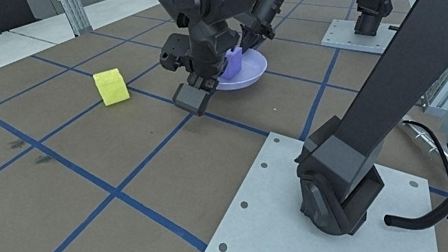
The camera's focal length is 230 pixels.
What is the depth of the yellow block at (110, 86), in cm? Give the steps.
Actual size ≈ 8.2 cm
Opposite edges: (105, 71), (117, 102)
Size in the image = sqrt((117 - 105)^2 + (102 - 71)^2) = 33 px
Depth = focal length * actual size / size in the image = 230 * 8.2 / 33 = 57.2 cm
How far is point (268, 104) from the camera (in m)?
0.536
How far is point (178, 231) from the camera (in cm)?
32.4
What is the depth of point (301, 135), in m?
0.455
